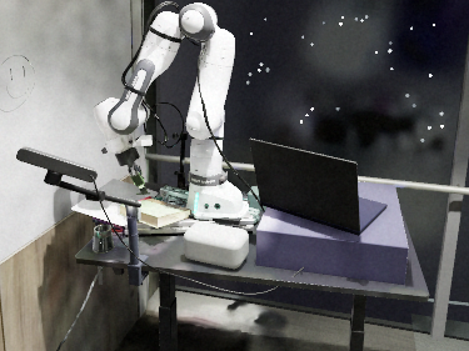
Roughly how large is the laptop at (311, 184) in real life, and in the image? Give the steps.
True size ≈ 46.1 cm
Edges: (253, 166), (386, 208)
Size in the image = √((386 - 253)² + (208 - 166)²) = 139 px
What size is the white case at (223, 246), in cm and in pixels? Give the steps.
True size ≈ 20.0 cm
Edges: (183, 238), (248, 251)
Size in the image = √((248 - 183)² + (251 - 238)²) = 66 px
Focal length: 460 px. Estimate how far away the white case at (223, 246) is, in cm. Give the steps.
Distance from the camera = focal length · true size / size in the image = 460 · 20.0 / 66 = 139.4 cm
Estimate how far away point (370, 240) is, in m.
1.336
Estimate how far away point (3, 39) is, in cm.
145.3
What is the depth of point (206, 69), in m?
1.498
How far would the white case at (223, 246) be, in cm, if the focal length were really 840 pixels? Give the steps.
Distance from the camera = focal length · true size / size in the image = 840 · 20.0 / 66 = 254.5 cm
